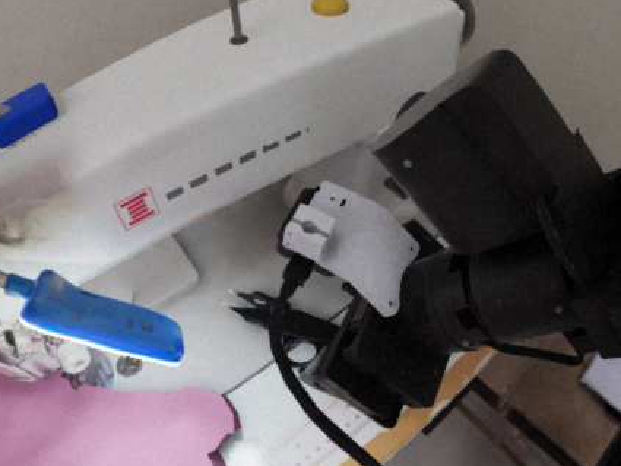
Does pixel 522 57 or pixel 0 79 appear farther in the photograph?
pixel 522 57

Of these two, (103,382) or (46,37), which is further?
(46,37)

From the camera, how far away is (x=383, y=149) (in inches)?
6.71

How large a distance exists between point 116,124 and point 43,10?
2.786ft

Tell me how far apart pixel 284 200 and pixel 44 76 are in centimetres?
77.9

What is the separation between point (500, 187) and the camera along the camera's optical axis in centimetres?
15.8

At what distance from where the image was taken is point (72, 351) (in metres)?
0.229

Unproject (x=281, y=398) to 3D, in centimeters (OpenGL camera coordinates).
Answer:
(-2.2, -13.2, -34.3)

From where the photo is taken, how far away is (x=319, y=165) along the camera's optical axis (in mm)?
400

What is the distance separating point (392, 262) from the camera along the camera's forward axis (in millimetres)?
245

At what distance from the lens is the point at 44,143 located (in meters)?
0.209

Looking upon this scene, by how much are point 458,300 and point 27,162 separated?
0.750 ft

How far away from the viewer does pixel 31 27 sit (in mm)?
775

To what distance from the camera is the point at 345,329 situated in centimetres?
24.6

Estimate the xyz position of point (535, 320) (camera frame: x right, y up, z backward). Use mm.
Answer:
(99, -38, -177)

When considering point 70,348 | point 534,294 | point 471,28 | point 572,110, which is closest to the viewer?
point 534,294

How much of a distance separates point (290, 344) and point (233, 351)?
5.0 cm
